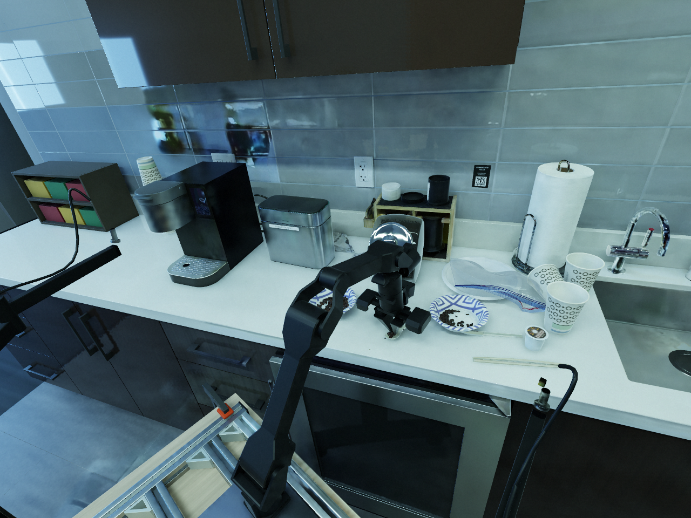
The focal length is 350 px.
Operator: Which of the two, the black cylinder located at [439, 183] or the paper cup located at [562, 297], is further from the camera? Answer in a sentence.
Robot: Of the black cylinder located at [439, 183] and the paper cup located at [562, 297], the one farther from the camera is the black cylinder.
Operator: distance from camera to the coffee machine located at [208, 217] in inches? Answer in a sentence.
Robot: The coffee machine located at [208, 217] appears at a camera distance of 45.7 in.
Operator: Length of the drip tray located at [214, 272] in inches? Answer in a sentence.
Robot: In real life, the drip tray located at [214, 272] is about 8.1 in long.
